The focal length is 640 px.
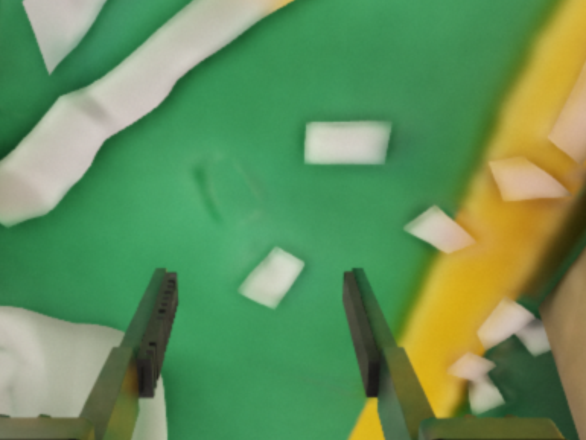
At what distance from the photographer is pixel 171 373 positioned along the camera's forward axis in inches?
14.61

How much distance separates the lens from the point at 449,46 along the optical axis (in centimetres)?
26.9

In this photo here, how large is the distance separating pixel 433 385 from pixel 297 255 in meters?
0.13

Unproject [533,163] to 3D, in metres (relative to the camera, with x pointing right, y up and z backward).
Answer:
(0.112, 0.026, -0.302)

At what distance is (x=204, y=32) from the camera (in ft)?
0.83

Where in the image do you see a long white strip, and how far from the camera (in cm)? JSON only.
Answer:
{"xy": [23, 172], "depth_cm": 27.6}

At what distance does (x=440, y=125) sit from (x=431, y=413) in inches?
6.88

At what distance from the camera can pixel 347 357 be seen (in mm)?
369

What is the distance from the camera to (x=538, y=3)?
0.855 ft

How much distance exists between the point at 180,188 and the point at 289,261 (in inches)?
2.64

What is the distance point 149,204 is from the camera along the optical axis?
1.004ft

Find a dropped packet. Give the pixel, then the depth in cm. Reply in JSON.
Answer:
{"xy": [370, 148], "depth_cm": 29.0}

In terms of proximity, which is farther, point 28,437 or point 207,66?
point 207,66

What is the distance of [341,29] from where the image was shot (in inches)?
10.34

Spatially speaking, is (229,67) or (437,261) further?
(437,261)

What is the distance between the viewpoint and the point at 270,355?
366mm

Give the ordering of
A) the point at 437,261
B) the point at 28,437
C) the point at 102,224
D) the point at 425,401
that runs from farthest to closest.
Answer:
the point at 437,261, the point at 102,224, the point at 425,401, the point at 28,437

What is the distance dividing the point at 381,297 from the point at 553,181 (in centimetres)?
10.4

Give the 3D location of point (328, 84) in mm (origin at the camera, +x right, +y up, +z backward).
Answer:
(15, 59, -276)
